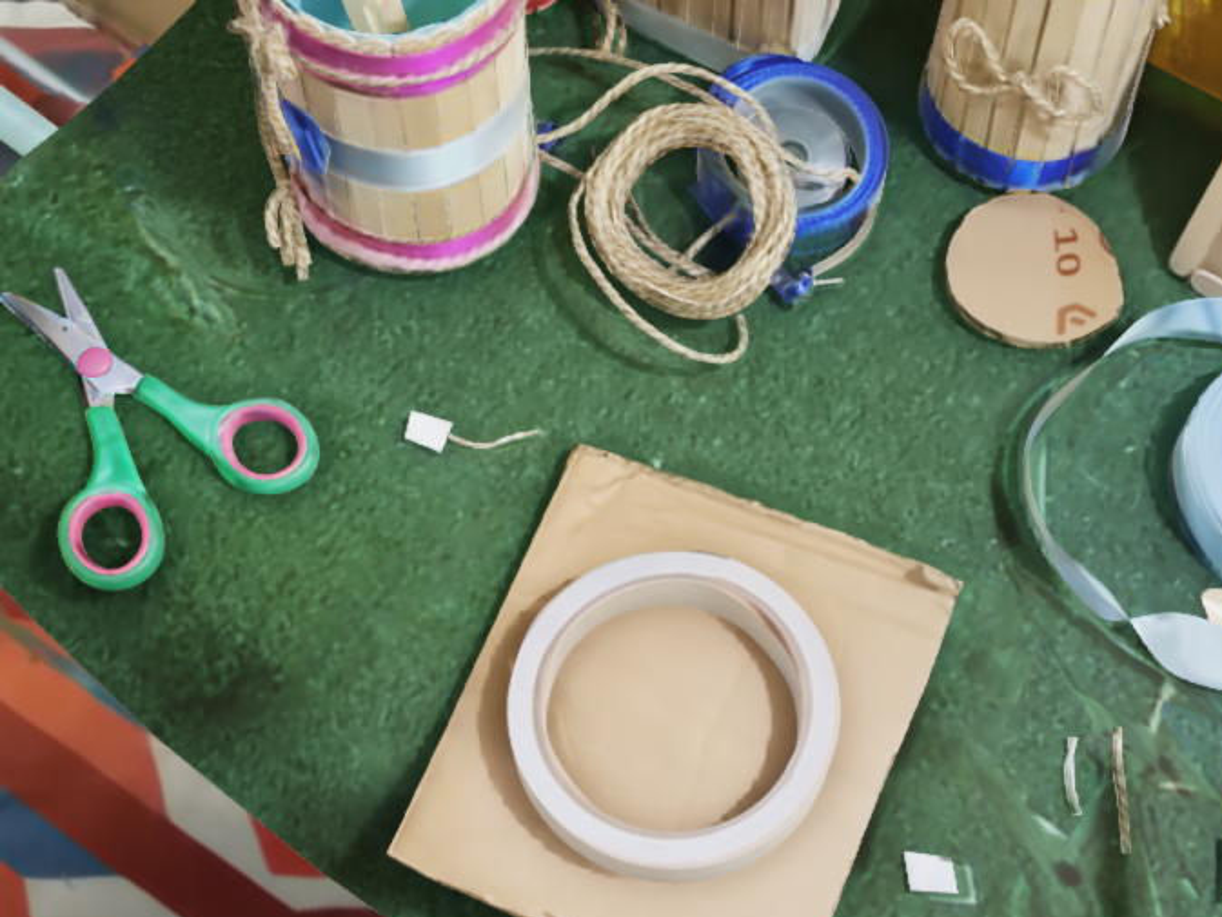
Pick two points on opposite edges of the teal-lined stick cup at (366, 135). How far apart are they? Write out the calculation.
True span ≈ 8.9 cm
Endpoints: (261, 140), (537, 128)
Span in pixels = √((537 − 261)² + (140 − 128)²) = 276 px
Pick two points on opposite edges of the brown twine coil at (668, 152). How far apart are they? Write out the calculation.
True span ≈ 8.1 cm
Endpoints: (588, 271), (720, 77)
Span in pixels = √((720 − 588)² + (271 − 77)²) = 235 px
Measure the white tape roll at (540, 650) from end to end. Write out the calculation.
True span ≈ 10.2 cm
Endpoints: (619, 872), (724, 556)
Span in pixels = √((724 − 619)² + (872 − 556)²) = 333 px
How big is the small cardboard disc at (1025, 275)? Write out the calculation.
True span ≈ 5.9 cm
Endpoints: (955, 307), (1106, 239)
Span in pixels = √((1106 − 955)² + (307 − 239)²) = 166 px
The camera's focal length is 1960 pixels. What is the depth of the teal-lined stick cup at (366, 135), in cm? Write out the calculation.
Depth = focal length × true span ÷ span in pixels = 1960 × 8.9 ÷ 276 = 63.2 cm
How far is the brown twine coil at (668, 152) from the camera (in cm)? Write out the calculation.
Depth = focal length × true span ÷ span in pixels = 1960 × 8.1 ÷ 235 = 67.6 cm
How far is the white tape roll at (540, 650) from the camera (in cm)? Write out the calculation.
Depth = focal length × true span ÷ span in pixels = 1960 × 10.2 ÷ 333 = 60.0 cm
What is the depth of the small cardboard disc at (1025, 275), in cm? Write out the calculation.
Depth = focal length × true span ÷ span in pixels = 1960 × 5.9 ÷ 166 = 69.7 cm
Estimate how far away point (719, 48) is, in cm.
68.8
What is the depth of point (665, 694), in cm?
59.3
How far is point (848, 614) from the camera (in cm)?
60.8
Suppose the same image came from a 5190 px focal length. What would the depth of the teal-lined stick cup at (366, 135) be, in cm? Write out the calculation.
Depth = focal length × true span ÷ span in pixels = 5190 × 8.9 ÷ 276 = 167.4 cm
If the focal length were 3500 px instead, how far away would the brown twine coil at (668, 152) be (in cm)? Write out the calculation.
Depth = focal length × true span ÷ span in pixels = 3500 × 8.1 ÷ 235 = 120.6 cm
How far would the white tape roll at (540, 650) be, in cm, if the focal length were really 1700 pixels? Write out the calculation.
Depth = focal length × true span ÷ span in pixels = 1700 × 10.2 ÷ 333 = 52.1 cm
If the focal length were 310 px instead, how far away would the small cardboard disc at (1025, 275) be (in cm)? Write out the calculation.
Depth = focal length × true span ÷ span in pixels = 310 × 5.9 ÷ 166 = 11.0 cm
